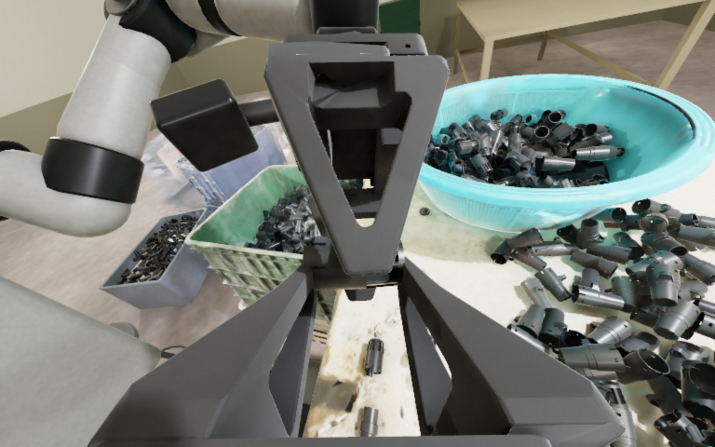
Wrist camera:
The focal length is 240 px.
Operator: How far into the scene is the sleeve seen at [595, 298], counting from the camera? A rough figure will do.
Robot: Roughly 31 cm.
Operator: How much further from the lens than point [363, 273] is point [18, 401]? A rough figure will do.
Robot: Roughly 21 cm.
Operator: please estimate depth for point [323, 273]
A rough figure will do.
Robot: Roughly 10 cm.
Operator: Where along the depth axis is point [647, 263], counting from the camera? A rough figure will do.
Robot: Roughly 30 cm.
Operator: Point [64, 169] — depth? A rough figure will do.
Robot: Roughly 27 cm.
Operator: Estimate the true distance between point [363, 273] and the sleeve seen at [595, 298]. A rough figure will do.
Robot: Roughly 39 cm.
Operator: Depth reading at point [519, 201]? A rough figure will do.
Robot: Roughly 30 cm.
